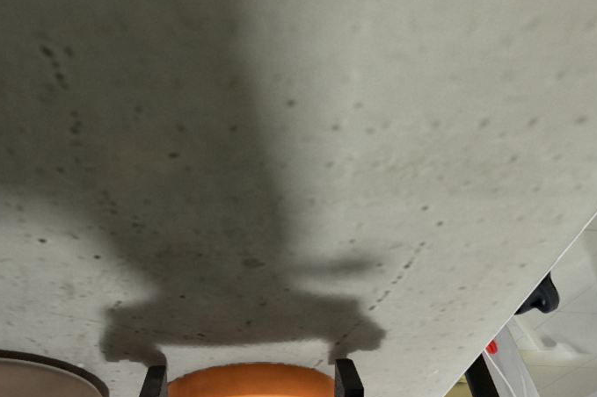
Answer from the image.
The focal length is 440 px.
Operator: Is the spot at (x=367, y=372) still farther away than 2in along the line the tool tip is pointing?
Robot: No.
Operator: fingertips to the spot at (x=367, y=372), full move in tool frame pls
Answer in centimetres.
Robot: Right: 5.5cm, down: 1.2cm, forward: 1.8cm.
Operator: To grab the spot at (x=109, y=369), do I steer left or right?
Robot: Left.
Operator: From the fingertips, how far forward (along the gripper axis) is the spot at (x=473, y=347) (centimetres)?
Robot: 0.7cm.
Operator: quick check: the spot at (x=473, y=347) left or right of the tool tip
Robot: Right.
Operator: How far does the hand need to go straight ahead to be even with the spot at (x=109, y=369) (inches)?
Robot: 0.4in.
